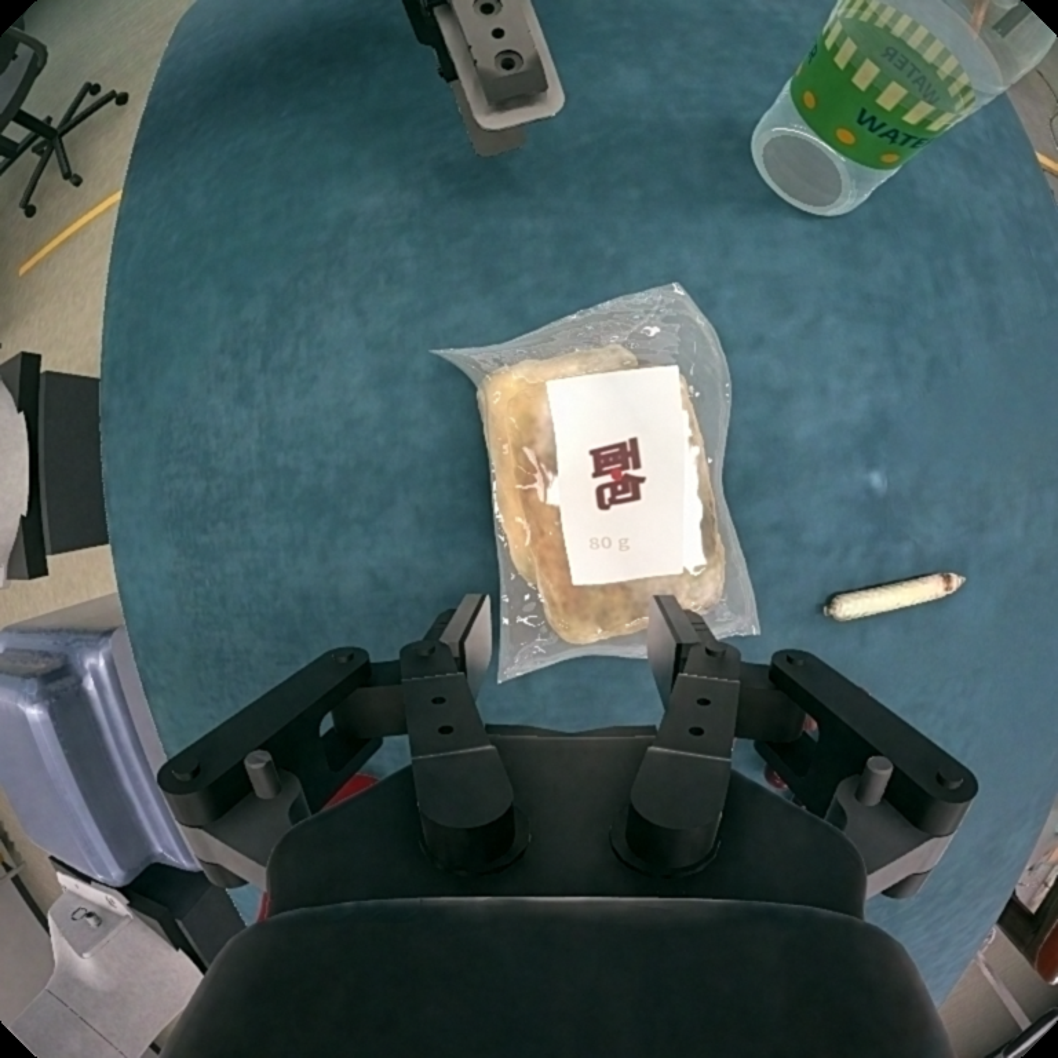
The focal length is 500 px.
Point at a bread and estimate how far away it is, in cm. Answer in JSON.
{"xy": [612, 416], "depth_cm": 16.3}
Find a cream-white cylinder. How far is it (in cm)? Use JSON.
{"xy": [854, 609], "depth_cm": 19.9}
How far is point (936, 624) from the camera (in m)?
0.209
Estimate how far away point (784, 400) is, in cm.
20.4
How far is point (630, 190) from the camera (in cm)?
19.7
